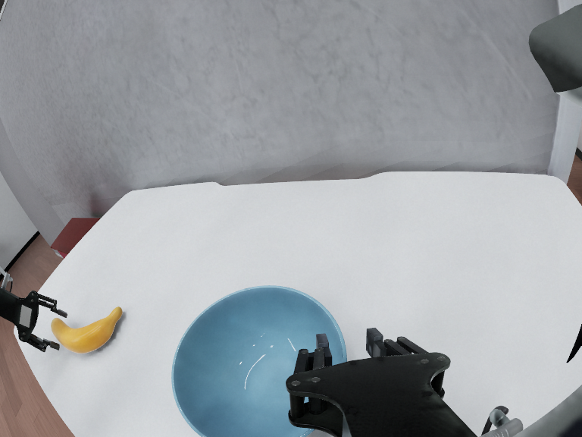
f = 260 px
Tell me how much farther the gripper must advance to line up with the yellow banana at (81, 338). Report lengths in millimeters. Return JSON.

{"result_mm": 98}

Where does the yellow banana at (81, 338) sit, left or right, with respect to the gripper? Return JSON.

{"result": "left"}

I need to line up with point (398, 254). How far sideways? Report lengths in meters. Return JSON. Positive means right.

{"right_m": 0.100}

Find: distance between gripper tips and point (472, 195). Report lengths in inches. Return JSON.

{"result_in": 13.6}

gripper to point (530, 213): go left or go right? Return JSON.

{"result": "right"}

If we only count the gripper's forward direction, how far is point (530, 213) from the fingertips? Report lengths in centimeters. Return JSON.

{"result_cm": 10.2}

